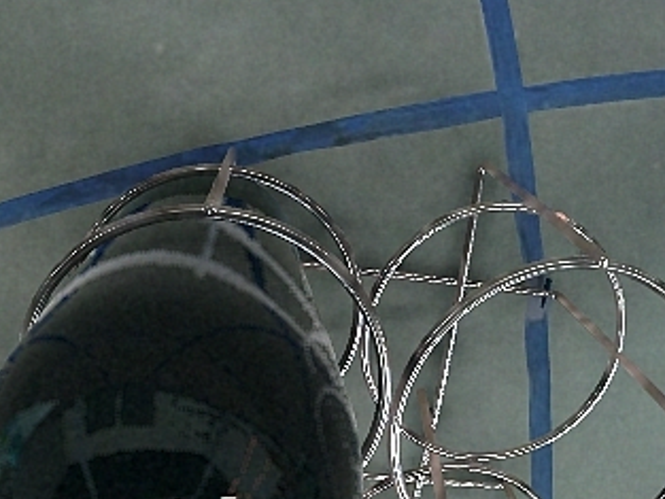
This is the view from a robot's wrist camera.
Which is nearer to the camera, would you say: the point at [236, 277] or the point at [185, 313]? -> the point at [185, 313]
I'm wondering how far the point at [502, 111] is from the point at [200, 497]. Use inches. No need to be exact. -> about 8 in
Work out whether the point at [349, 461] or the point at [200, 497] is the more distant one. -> the point at [349, 461]
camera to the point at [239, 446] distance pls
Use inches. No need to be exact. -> about 4 in
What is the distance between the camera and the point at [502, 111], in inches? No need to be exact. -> about 11 in
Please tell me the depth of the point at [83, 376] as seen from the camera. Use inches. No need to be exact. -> about 4 in
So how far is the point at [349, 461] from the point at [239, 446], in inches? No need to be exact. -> about 1 in
